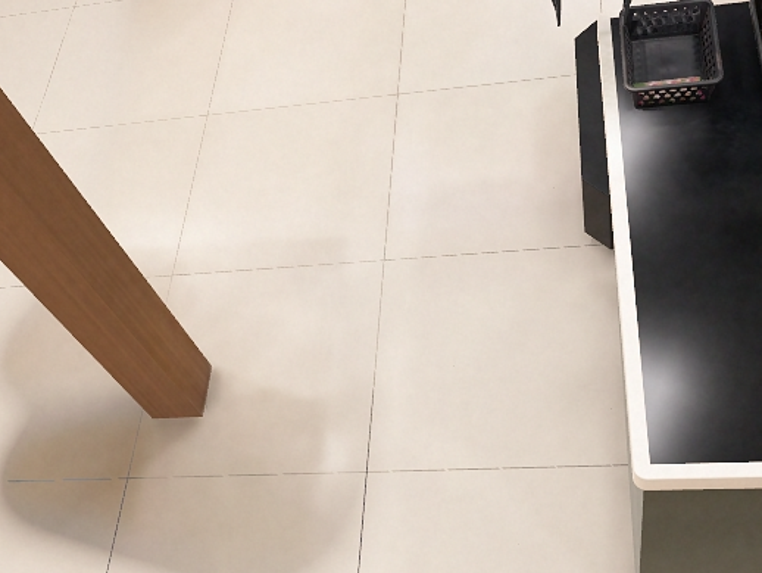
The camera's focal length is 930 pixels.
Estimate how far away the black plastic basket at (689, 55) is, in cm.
145.6
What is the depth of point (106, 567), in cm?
224.2
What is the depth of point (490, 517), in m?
2.110
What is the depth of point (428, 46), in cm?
292.5
